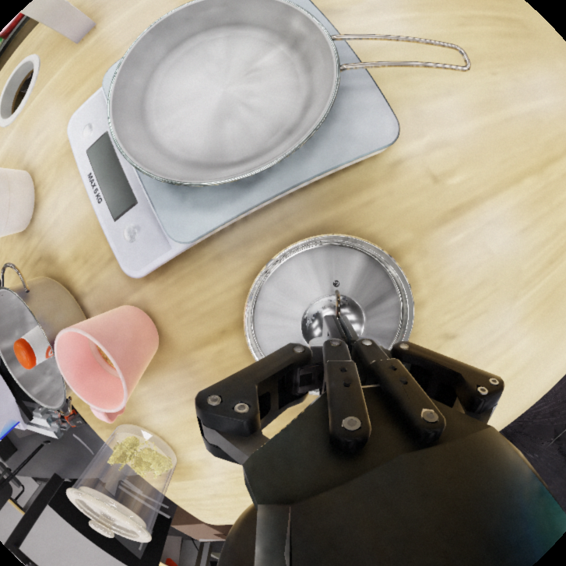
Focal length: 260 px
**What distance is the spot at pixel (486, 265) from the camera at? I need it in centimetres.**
16.5 centimetres

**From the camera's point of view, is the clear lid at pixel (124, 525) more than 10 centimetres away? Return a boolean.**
True

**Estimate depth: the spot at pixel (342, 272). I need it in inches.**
6.4 inches

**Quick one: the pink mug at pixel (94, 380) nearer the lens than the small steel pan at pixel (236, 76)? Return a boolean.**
False

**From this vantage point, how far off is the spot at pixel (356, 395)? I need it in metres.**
0.075 metres

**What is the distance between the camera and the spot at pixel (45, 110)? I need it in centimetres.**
13.5 centimetres

